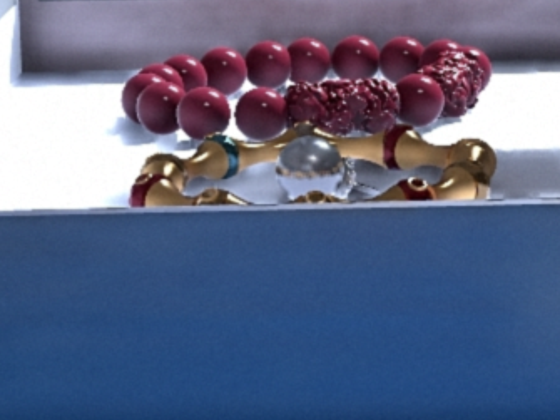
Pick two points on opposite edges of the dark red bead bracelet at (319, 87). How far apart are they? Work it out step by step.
True size: about 8.7 cm
Opposite edges: (120, 100), (491, 77)
Size in the image = sqrt((491 - 120)^2 + (100 - 77)^2) = 372 px
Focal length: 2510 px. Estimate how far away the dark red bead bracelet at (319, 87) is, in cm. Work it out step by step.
Distance from the camera = focal length * true size / size in the image = 2510 * 8.7 / 372 = 58.7 cm
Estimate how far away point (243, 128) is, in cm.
55.0
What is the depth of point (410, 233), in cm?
35.0
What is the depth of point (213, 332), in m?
0.355
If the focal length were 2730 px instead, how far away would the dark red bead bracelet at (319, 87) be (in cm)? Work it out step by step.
Distance from the camera = focal length * true size / size in the image = 2730 * 8.7 / 372 = 63.8 cm
